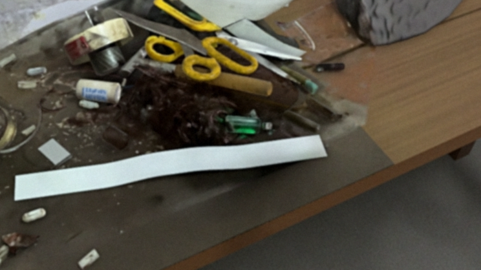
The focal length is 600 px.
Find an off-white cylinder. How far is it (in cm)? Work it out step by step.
Position in the image: (95, 91)
Edge pixels: (76, 88), (120, 93)
Apparent size = sqrt((120 - 76)^2 + (93 - 88)^2) = 44 px
Real size: about 6.4 cm
Depth = focal length * real size / apparent size = 600 * 6.4 / 44 = 87.3 cm
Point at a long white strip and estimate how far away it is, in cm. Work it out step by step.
Position in the image: (196, 159)
Edge pixels: (15, 186), (321, 143)
Apparent size = sqrt((321 - 15)^2 + (186 - 143)^2) = 309 px
Real size: about 41.9 cm
Depth = focal length * real size / apparent size = 600 * 41.9 / 309 = 81.4 cm
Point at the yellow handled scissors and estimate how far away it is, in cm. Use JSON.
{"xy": [168, 31], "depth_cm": 90.5}
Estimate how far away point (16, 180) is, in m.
0.785
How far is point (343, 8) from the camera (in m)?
1.056
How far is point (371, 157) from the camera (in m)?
0.837
